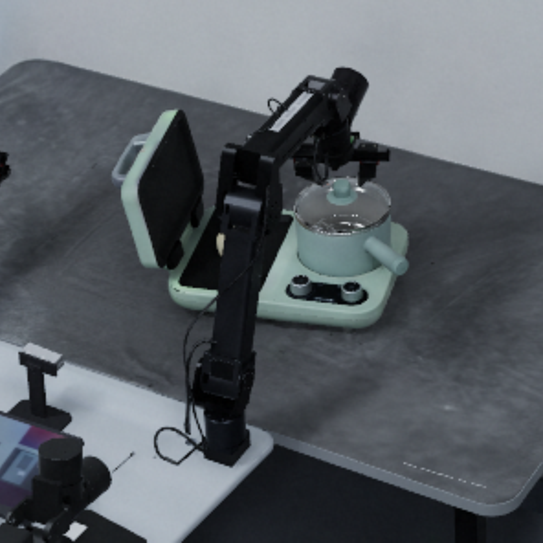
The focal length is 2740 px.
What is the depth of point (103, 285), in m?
4.588
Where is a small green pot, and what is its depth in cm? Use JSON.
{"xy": [354, 259], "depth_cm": 443.8}
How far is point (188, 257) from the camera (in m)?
4.535
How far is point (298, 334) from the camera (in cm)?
443.1
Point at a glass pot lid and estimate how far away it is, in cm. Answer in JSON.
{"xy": [343, 199], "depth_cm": 444.7}
